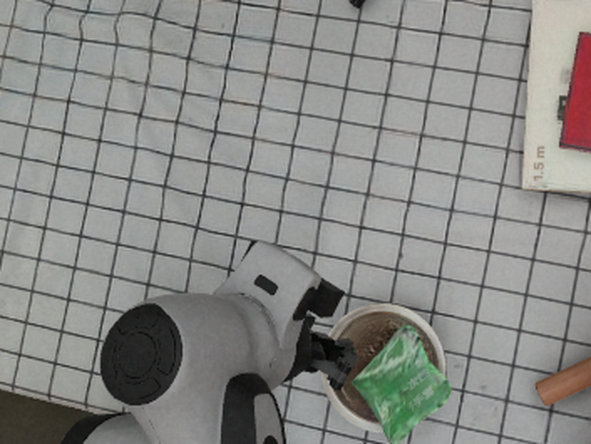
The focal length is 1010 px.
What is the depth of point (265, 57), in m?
1.16
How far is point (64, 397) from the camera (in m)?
1.19
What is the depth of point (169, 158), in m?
1.18
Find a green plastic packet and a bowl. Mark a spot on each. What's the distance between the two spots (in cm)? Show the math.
Green plastic packet: pixel (411, 379), depth ≈ 104.6 cm
Bowl: pixel (355, 317), depth ≈ 106.8 cm
Offset in the image plane ≈ 8.3 cm
Depth offset = 106.8 - 104.6 = 2.2 cm
Straight-line distance = √(offset in the image plane² + depth offset²) = √(8.3² + 2.2²) = 8.6 cm
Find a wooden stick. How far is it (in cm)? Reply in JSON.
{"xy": [583, 372], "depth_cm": 104.0}
